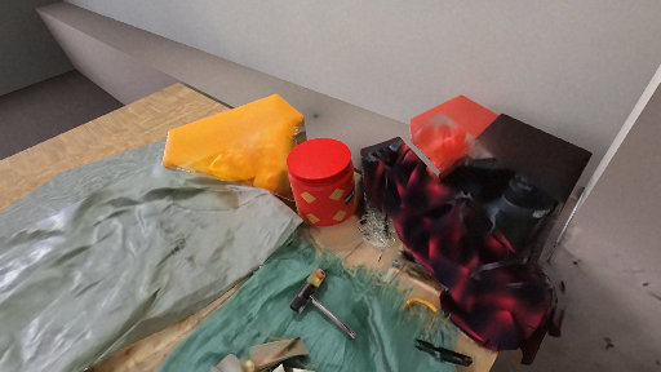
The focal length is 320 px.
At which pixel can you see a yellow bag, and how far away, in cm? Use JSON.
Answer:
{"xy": [240, 137], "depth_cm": 92.4}

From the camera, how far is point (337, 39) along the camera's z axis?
116.4 centimetres

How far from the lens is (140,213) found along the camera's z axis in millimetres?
948

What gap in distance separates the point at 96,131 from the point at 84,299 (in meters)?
0.90

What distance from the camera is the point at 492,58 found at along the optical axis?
2.738ft

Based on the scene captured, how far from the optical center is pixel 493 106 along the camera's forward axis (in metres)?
0.90

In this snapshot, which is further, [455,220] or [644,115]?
[455,220]

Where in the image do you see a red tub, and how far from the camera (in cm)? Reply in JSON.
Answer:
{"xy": [338, 196], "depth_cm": 78.7}

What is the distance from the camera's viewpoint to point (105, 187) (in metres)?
1.07

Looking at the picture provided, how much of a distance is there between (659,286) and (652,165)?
0.25m

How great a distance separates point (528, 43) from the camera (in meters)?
0.76

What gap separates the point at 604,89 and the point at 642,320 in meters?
0.49

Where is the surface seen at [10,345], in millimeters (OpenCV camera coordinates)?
(-695, 347, 693)

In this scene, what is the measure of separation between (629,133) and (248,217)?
0.78 meters

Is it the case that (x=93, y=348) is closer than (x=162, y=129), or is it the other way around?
(x=93, y=348)

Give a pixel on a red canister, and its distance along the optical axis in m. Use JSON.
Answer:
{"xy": [309, 165], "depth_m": 0.768}

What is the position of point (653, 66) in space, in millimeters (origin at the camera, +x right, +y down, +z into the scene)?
(644, -238, 634)

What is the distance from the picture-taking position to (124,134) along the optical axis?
132.2cm

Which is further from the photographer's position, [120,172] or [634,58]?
[120,172]

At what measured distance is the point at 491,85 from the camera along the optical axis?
2.876 feet
